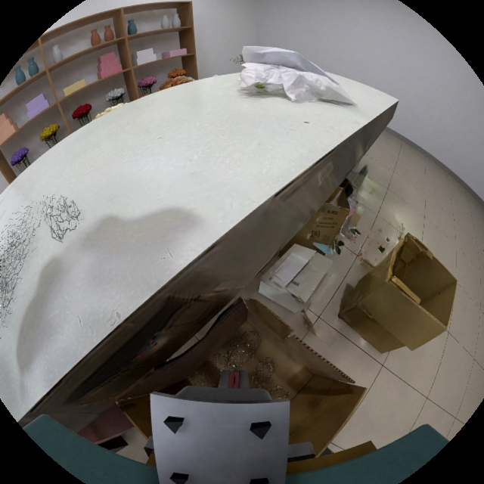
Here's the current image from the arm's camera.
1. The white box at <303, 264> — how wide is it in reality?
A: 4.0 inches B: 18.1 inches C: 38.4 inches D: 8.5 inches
D
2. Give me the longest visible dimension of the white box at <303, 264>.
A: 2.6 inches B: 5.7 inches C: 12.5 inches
C
